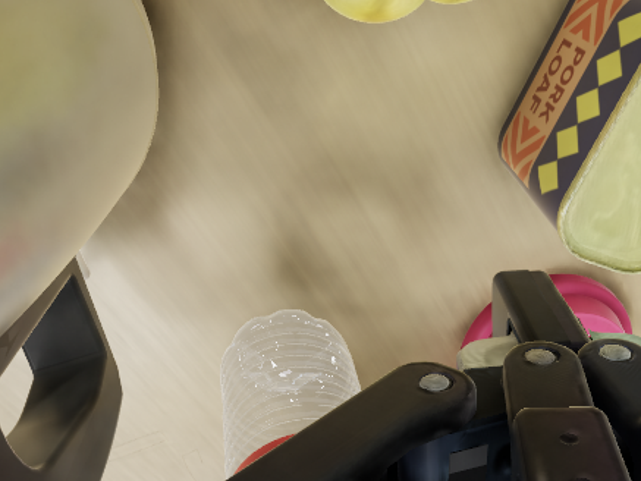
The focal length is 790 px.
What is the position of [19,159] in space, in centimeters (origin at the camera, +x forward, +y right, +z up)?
(18.4, -6.7, 1.8)

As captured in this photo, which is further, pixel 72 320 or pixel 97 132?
pixel 72 320

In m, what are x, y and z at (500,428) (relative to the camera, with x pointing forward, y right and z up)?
(0.117, 0.027, -0.029)

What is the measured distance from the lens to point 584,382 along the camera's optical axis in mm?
115

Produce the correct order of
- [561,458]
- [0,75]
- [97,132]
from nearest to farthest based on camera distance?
[561,458]
[0,75]
[97,132]

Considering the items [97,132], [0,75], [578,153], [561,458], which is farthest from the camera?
[578,153]

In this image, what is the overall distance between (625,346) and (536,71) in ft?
0.78

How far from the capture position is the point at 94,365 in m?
0.30

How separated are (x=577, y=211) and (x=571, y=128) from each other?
3.3 centimetres

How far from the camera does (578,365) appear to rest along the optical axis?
0.391 ft

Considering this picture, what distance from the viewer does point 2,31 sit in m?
0.20

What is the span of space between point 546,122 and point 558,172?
3.0cm

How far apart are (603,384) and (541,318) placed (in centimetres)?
2.7

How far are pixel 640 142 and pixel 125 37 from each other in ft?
0.59

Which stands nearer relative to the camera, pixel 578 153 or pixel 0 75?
pixel 0 75

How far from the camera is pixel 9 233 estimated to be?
17.7 centimetres

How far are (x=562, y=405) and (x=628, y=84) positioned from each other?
191mm

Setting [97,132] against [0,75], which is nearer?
[0,75]

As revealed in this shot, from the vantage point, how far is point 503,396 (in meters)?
0.12

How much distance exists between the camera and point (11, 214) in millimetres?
178

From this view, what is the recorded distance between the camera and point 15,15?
0.21 metres

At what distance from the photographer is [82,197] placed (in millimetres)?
219

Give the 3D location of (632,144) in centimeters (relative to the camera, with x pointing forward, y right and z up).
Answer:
(27.8, 11.2, 3.4)
